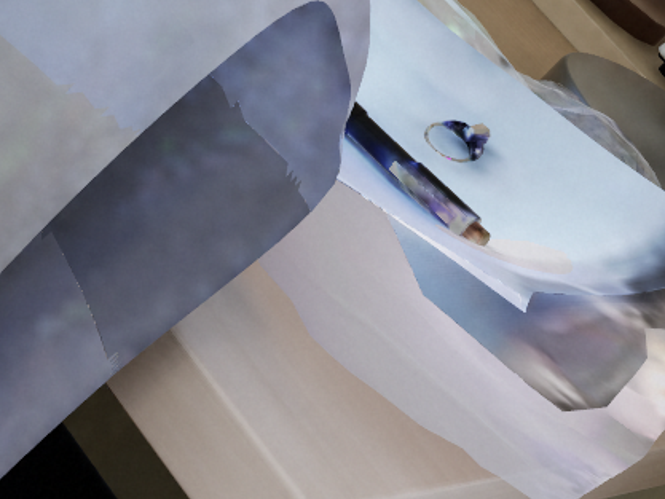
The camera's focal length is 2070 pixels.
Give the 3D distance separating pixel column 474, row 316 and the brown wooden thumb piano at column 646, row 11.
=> 57.3 cm
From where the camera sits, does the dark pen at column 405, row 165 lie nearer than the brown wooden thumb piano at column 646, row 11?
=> yes
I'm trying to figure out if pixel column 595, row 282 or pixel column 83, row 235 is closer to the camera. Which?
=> pixel column 83, row 235
